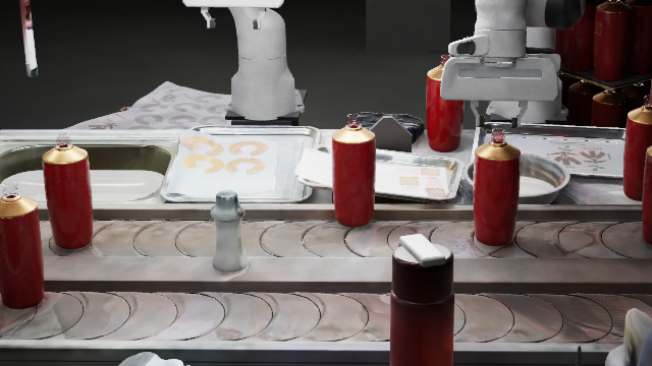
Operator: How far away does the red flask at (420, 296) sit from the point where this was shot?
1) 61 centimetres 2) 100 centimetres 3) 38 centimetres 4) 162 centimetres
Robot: 4
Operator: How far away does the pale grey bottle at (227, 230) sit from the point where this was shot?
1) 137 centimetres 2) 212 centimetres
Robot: 2
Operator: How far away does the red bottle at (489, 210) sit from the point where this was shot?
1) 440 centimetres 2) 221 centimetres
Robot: 2
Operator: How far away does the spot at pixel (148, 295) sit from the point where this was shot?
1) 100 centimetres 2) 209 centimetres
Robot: 2
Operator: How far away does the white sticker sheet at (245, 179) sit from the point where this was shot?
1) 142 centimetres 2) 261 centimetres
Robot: 2
